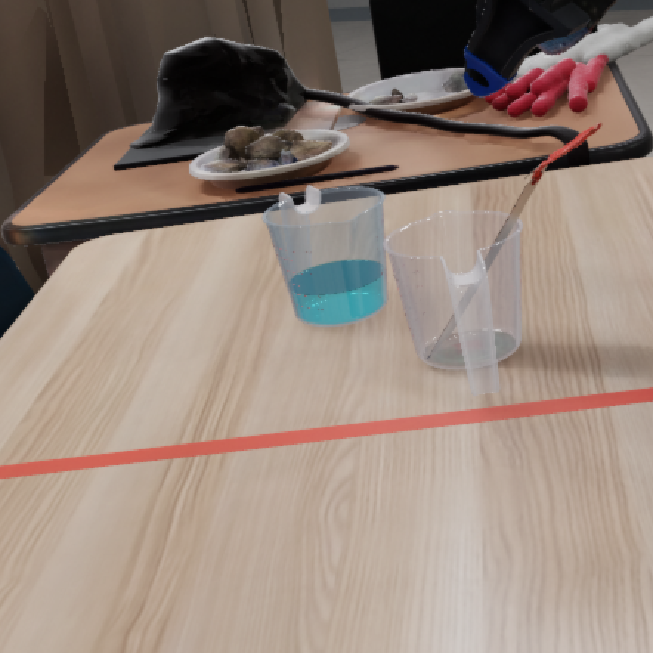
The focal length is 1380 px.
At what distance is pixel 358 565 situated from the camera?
28.49 inches

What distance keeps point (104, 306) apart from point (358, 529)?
0.506 meters

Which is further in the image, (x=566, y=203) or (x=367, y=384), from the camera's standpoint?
(x=566, y=203)

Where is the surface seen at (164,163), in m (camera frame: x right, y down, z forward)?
(-0.191, -0.193, 1.643)

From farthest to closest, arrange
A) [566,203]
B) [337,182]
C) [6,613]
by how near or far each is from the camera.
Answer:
[337,182] > [566,203] > [6,613]

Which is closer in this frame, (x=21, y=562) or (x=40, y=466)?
(x=21, y=562)

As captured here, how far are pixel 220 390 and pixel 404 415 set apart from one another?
155mm

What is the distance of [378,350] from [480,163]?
18.11 inches

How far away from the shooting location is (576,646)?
2.047ft

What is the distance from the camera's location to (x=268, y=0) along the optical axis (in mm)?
2333

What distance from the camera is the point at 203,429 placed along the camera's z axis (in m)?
0.921

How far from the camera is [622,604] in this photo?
648mm

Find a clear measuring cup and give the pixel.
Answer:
(458,268)

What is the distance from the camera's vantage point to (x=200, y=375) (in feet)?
3.317

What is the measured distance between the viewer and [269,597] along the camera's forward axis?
70.9 centimetres

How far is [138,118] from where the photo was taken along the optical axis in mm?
2304

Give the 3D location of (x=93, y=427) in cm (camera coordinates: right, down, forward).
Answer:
(-16.0, 7.0, 95.6)

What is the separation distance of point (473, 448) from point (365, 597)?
0.531ft
